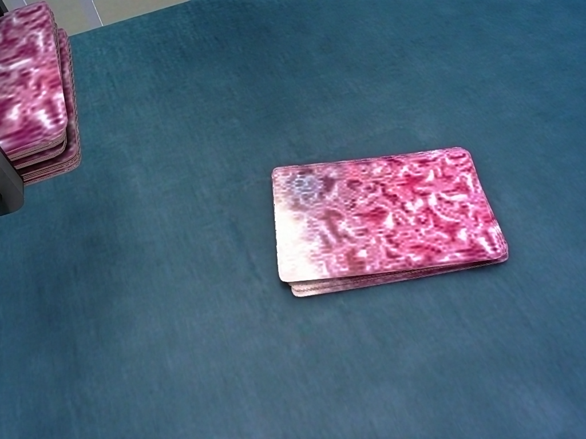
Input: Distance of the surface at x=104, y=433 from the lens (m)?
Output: ~0.208 m
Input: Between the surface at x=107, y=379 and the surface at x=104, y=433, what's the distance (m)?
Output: ~0.020 m
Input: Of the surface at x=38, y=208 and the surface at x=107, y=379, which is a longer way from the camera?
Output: The surface at x=38, y=208
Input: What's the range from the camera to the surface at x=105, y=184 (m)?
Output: ~0.277 m
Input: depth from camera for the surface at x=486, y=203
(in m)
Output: ~0.240 m
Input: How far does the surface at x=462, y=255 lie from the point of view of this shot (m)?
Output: ~0.227 m
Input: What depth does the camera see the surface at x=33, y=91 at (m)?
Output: ~0.150 m
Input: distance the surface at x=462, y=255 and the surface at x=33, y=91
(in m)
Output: ~0.159 m
